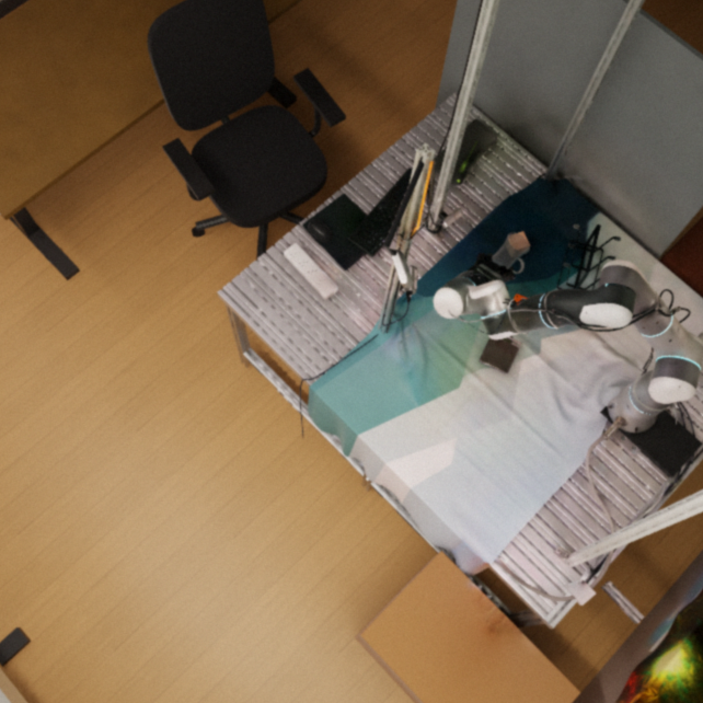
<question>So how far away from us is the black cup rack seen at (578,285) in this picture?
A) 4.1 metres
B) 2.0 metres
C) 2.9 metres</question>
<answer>C) 2.9 metres</answer>
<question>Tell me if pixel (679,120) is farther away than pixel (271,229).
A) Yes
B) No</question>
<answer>B) No</answer>
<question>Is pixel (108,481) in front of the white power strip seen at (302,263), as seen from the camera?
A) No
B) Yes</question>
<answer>A) No</answer>
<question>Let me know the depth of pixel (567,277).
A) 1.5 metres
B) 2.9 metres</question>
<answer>B) 2.9 metres</answer>
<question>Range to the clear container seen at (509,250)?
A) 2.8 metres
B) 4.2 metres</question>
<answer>A) 2.8 metres</answer>
